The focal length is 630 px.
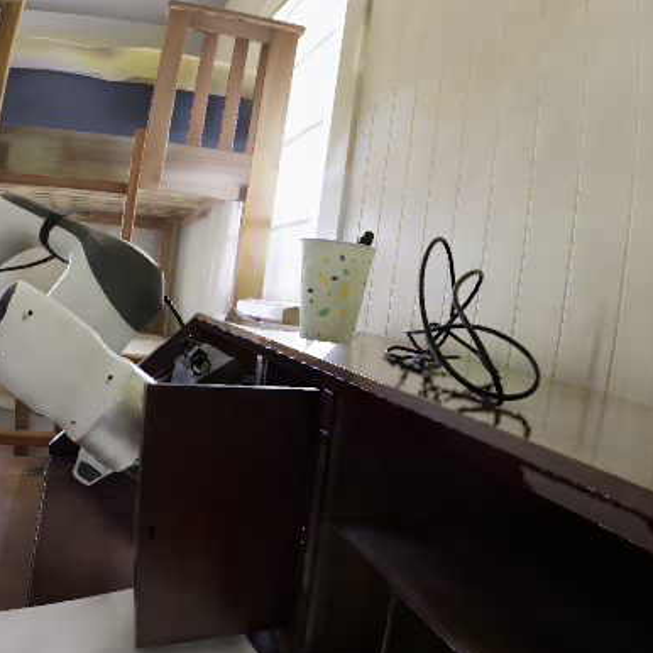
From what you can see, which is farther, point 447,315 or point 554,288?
point 447,315

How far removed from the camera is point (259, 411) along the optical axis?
0.490 metres

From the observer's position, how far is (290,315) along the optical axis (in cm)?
89.9

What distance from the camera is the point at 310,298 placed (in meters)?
0.686

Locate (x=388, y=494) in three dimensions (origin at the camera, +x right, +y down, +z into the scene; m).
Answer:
(0.050, 0.134, 0.489)

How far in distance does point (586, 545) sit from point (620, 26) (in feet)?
1.765

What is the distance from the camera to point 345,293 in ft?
2.231

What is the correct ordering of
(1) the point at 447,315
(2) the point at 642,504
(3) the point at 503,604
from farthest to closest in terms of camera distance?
(1) the point at 447,315, (3) the point at 503,604, (2) the point at 642,504

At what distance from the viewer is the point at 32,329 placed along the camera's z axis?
1.526 feet

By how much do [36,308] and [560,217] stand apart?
0.545m

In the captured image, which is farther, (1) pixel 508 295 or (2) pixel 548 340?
(1) pixel 508 295

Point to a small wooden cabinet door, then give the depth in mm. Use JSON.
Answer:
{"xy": [246, 557], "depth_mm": 496}

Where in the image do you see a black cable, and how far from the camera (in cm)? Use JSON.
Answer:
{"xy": [423, 361], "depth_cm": 54.7}

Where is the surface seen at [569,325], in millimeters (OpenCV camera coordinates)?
(260, -5, 644)

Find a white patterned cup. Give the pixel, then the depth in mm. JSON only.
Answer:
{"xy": [340, 281], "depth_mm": 676}

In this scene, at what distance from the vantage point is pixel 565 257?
0.659 m

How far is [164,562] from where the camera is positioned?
1.501ft

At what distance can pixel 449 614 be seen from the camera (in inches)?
12.96

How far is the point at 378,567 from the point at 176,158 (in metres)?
1.293

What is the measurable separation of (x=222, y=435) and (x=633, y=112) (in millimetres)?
510
